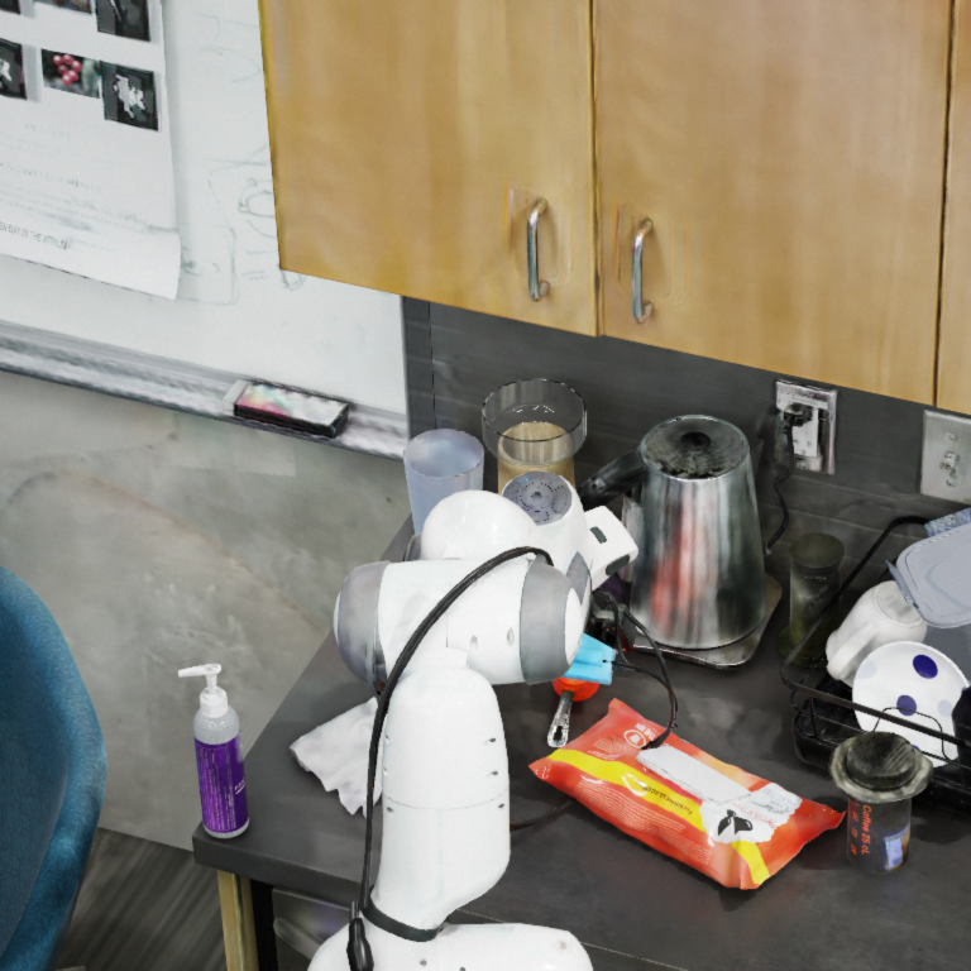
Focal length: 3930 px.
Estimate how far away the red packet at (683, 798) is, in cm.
422.5
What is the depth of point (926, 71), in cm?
352.5
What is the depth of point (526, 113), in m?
3.71
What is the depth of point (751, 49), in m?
3.58
